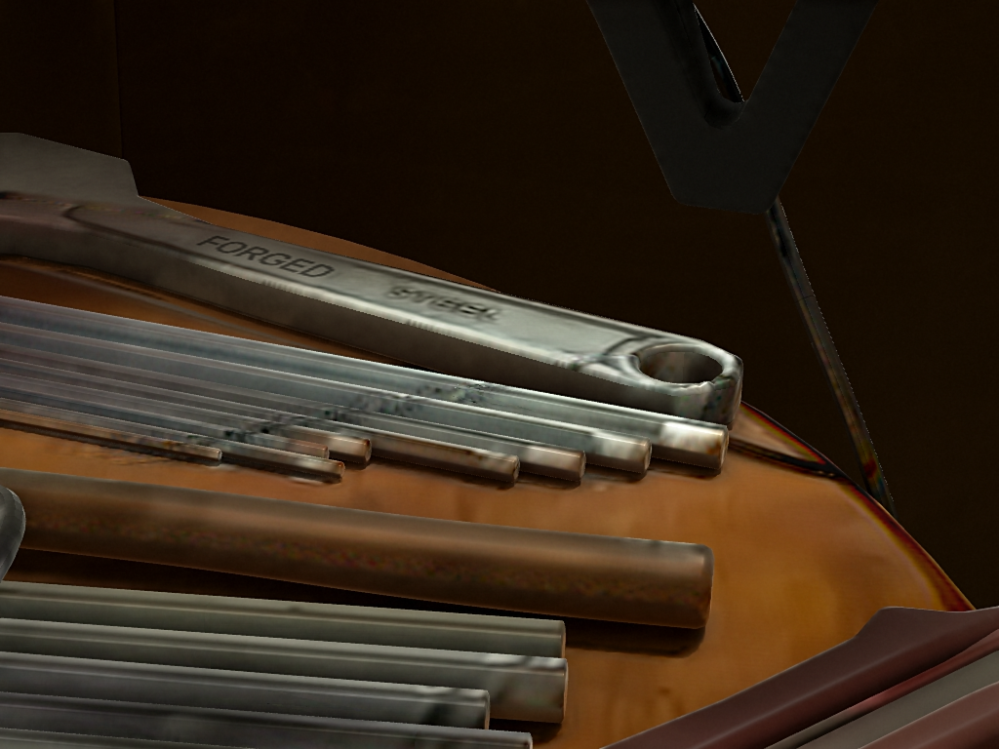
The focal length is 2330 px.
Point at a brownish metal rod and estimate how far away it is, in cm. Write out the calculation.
Pixel: (257, 547)
Opposite edges: (349, 589), (358, 509)
Apparent span = sqrt((358 - 349)^2 + (589 - 509)^2) = 81 px
True span ≈ 1.4 cm
Distance = focal length * true span / apparent span = 2330 * 1.4 / 81 = 40.3 cm
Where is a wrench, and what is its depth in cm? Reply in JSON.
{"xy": [567, 351], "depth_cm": 48.1}
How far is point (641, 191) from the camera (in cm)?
101.4
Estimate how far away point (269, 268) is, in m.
0.518
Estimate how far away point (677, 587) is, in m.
0.395
